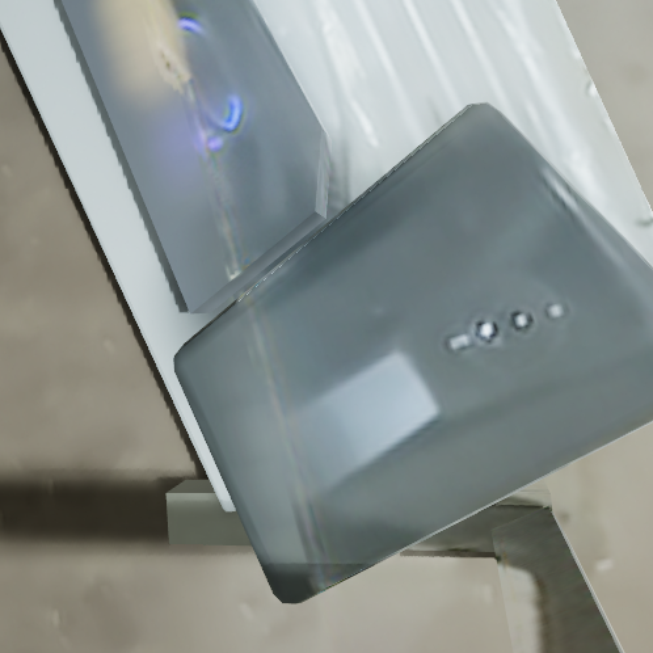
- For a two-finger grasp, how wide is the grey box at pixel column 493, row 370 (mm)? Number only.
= 133
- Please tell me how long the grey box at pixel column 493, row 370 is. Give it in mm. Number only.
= 189
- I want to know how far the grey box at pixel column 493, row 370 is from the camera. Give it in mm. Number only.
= 253
